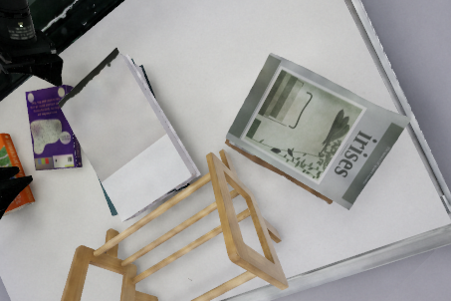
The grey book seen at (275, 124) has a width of 147 millimeters.
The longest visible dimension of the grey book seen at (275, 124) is 218 millimeters.
